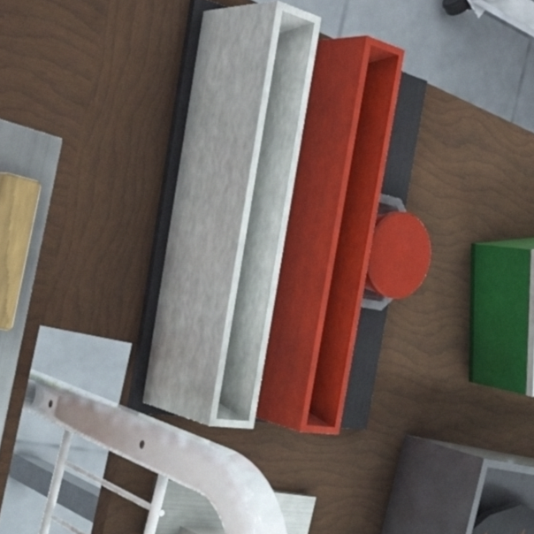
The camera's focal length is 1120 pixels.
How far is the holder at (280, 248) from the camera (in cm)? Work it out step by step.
True size ≈ 16.7 cm
Edge pixels: (248, 428), (312, 14)
Size in pixels = √((312 - 248)² + (428 - 14)²) = 419 px
Distance from the camera = focal length × true size / size in pixels = 1120 × 16.7 / 419 = 44.6 cm
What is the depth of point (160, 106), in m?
0.467
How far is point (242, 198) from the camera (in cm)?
43.7
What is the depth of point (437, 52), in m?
1.751
